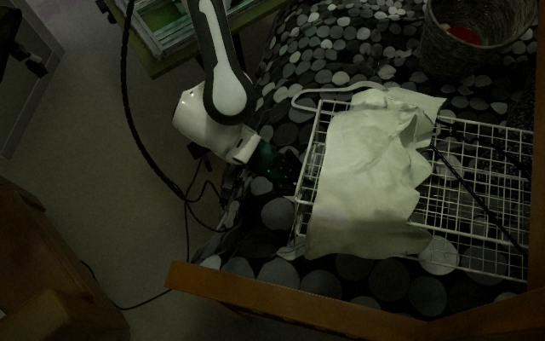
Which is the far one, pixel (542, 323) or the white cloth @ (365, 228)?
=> The white cloth @ (365, 228) is further.
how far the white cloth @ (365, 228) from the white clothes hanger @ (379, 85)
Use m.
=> roughly 0.62 metres
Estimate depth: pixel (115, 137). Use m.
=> Roughly 2.28 metres.
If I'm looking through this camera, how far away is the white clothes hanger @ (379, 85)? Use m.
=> Depth: 1.36 metres.
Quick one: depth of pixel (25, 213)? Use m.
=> The camera is 1.70 metres from pixel (25, 213).
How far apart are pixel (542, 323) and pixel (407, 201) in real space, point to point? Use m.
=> Roughly 0.41 metres.
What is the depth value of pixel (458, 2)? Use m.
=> The camera is 1.34 metres from pixel (458, 2).
